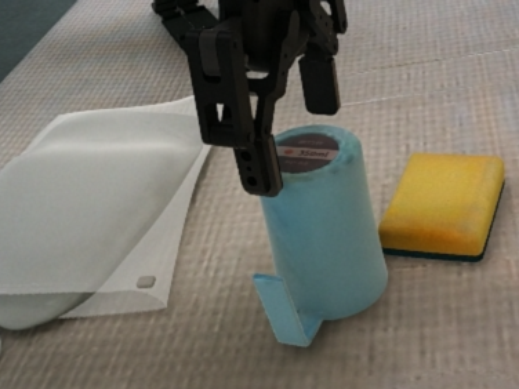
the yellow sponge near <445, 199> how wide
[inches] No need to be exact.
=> 3 in
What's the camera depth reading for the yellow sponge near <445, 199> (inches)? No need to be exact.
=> 21 in
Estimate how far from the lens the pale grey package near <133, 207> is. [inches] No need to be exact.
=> 23 in
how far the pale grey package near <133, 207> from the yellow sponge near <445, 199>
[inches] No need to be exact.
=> 9 in
